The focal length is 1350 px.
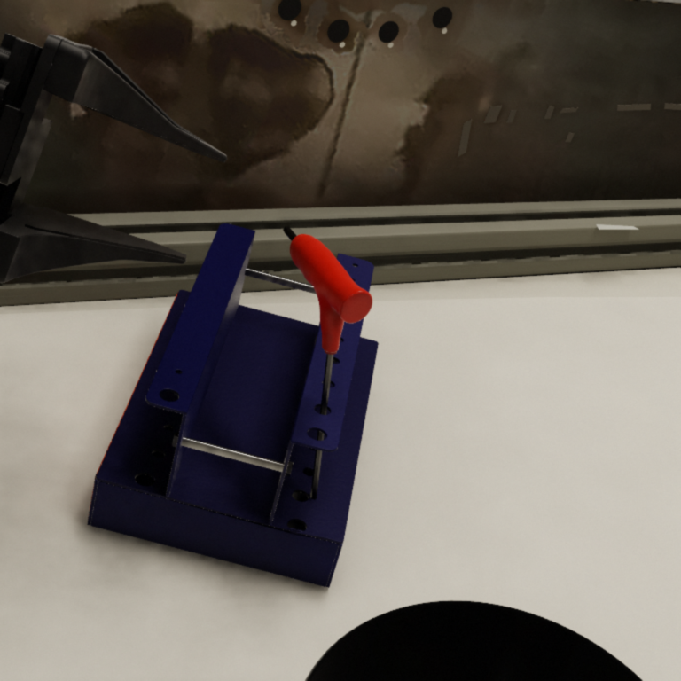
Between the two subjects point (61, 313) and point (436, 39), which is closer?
point (61, 313)

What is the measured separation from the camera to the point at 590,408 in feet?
2.800

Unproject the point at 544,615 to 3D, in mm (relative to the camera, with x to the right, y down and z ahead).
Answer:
(103, 139, 680)

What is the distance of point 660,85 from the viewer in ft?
3.323

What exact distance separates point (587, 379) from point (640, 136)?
0.817 feet

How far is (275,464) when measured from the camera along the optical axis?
63.1cm

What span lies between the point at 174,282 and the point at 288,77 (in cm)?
15.0

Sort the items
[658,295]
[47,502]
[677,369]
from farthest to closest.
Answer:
[658,295], [677,369], [47,502]

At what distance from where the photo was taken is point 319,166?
91.2cm

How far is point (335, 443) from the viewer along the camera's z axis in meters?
0.620

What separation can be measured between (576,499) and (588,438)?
0.066m

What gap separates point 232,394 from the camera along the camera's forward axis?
2.366 ft

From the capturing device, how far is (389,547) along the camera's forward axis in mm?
696

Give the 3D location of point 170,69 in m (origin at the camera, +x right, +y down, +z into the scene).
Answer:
(-0.103, -0.165, 0.818)

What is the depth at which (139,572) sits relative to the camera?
2.094 feet

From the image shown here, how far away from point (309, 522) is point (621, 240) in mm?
455

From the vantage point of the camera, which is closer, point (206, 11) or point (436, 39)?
point (206, 11)
